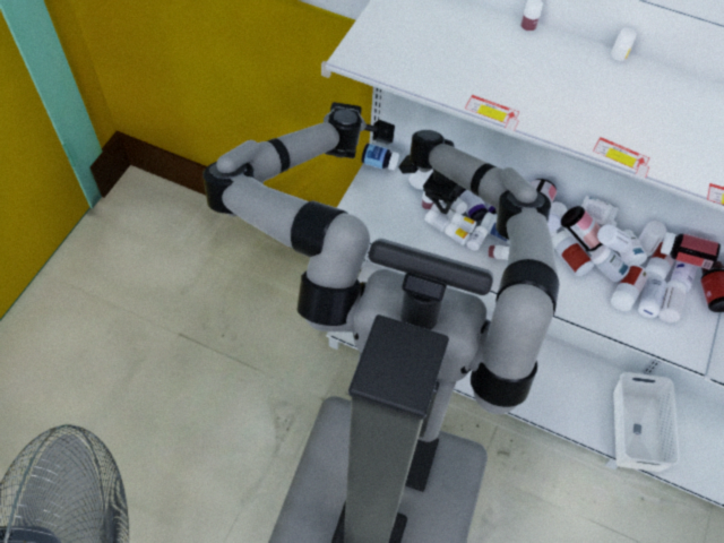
Say how far the surface at (604, 223) is from the white plastic basket at pixel (641, 398). (Unit: cm)
Answer:
71
What distance is there between the surface at (523, 488) and the white bottle at pixel (671, 307) (cm)?
Answer:
78
I want the one farther from the camera, the surface at (105, 199) or the white plastic basket at pixel (641, 398).
Answer:
surface at (105, 199)
depth of the dark bottle at pixel (379, 160)
(Unit: cm)
Answer:
190
